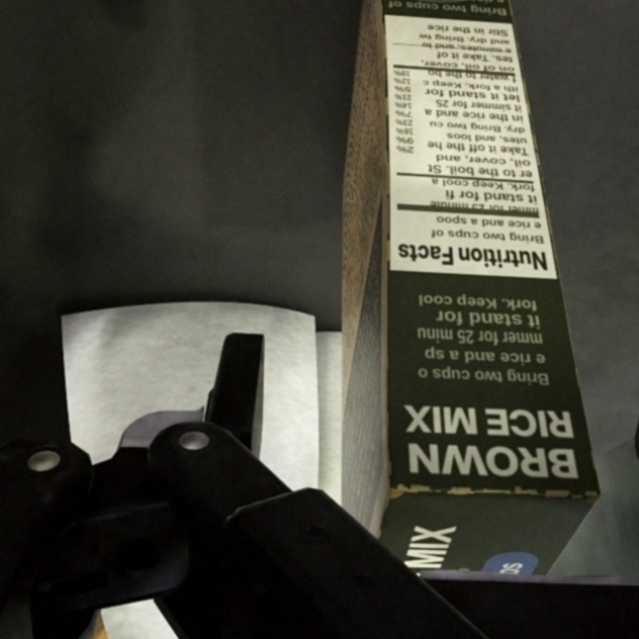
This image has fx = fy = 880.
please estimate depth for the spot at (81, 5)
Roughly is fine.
0.27 m.

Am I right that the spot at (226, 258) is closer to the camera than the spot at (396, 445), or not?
No.

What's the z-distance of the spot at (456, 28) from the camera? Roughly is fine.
0.20 m.

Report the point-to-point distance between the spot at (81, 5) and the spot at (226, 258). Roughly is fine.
0.12 m.

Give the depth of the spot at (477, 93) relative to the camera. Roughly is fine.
0.19 m.

